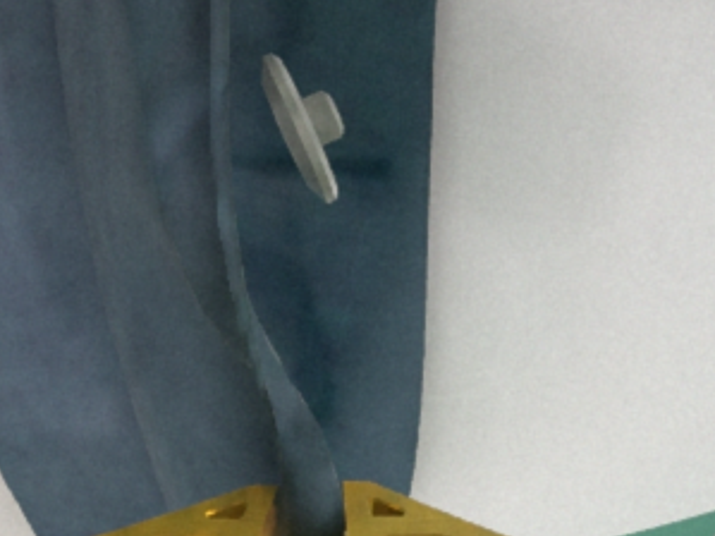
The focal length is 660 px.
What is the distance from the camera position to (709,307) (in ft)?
0.930

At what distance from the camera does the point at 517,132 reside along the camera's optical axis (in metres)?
0.223

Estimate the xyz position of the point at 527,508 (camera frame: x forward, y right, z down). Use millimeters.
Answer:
(326, 89, 126)

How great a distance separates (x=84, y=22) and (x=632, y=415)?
29.9cm

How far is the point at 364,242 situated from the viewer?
211mm

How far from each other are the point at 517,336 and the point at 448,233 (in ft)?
0.197

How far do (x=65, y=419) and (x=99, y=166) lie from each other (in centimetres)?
11.0

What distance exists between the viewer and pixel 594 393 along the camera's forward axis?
0.293 metres

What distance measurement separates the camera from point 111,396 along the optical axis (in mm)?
181

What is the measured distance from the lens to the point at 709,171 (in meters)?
0.247

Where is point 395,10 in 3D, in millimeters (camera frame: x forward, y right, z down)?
(179, 11, -73)

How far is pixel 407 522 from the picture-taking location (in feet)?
0.293

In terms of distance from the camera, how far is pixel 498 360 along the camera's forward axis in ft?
0.889

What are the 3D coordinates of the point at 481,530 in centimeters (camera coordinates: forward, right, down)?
(8.7, 1.7, 3.6)

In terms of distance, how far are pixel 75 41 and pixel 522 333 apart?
0.682 feet

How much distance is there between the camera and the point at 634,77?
22.1cm

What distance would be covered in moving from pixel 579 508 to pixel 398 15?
0.281m
